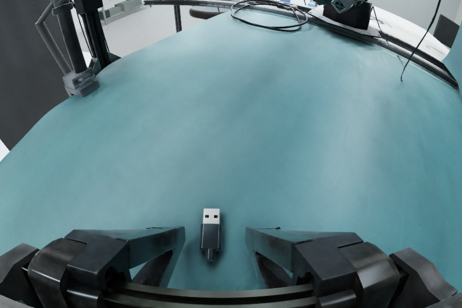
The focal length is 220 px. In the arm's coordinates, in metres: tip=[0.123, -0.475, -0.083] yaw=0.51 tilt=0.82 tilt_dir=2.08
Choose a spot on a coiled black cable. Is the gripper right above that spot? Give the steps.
Coiled black cable: pixel (276, 29)
Spot straight below the gripper: (215, 235)
Error right in the picture: about 0.120 m
Error up in the picture: about 0.414 m
Picture right, in the arm's axes = (cos(yaw), sin(yaw)) = (cos(0.51), sin(0.51)) = (0.873, 0.488)
Picture up, in the arm's axes = (-sin(yaw), cos(yaw)) = (-0.488, 0.873)
Move = error right * picture right + error up * picture up = 0.120 * (0.873, 0.488) + 0.414 * (-0.488, 0.873) = (-0.097, 0.420) m
Target = tip + move = (0.123, -0.475) + (-0.097, 0.420) = (0.026, -0.055) m
Length of the move = sqrt((-0.097)^2 + 0.420^2) = 0.431 m
Lined up (within 0.02 m)? 0.431 >= 0.02, so no
